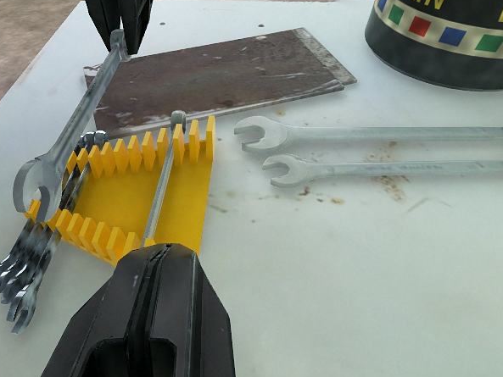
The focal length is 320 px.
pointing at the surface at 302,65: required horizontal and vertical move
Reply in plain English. Move 93 millimetres to the right and 54 millimetres up.
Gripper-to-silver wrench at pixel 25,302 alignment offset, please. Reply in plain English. Go 69 millimetres to the left and 41 millimetres down.
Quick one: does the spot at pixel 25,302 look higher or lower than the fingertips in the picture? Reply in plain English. In the picture, the spot at pixel 25,302 appears lower than the fingertips.
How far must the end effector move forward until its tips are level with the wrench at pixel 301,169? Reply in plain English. 102 millimetres.
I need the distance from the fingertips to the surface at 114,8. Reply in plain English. About 134 millimetres from the surface at 114,8.
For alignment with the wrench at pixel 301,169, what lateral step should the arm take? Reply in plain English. 72 millimetres to the right, more or less.
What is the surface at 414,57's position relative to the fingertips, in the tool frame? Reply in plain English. The surface at 414,57 is 174 millimetres to the right, 60 millimetres up and 188 millimetres forward.
